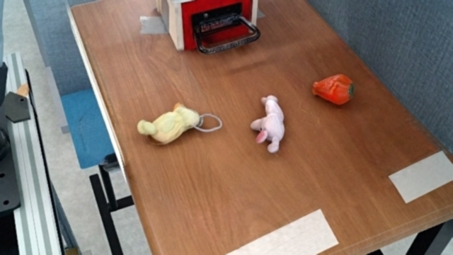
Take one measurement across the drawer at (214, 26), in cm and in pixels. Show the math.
Actual span ≈ 10.8 cm
Edges: (182, 28), (253, 24)
Span in the image = √((253 - 182)² + (28 - 24)²) = 71 px
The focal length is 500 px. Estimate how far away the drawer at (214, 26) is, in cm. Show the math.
Distance = focal length · actual span / span in the image = 500 · 10.8 / 71 = 76.1 cm
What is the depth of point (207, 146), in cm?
66.5
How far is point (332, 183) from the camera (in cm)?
62.8
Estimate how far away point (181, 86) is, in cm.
74.1
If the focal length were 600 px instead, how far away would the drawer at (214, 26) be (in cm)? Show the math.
Distance = focal length · actual span / span in the image = 600 · 10.8 / 71 = 91.3 cm
